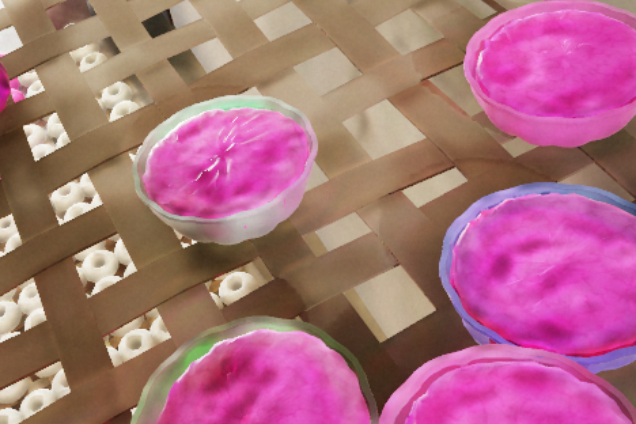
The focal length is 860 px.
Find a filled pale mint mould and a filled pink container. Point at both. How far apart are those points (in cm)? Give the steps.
Filled pale mint mould: pixel (265, 218), depth ≈ 27.9 cm
Filled pink container: pixel (610, 121), depth ≈ 28.2 cm
Difference in the image plane ≈ 11.8 cm
Depth difference = 28.2 - 27.9 = 0.3 cm
Total distance = √(difference in the image plane² + depth difference²) = √(11.8² + 0.3²) = 11.8 cm
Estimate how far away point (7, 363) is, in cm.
29.0
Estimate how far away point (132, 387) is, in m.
0.273
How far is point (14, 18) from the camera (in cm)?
43.3
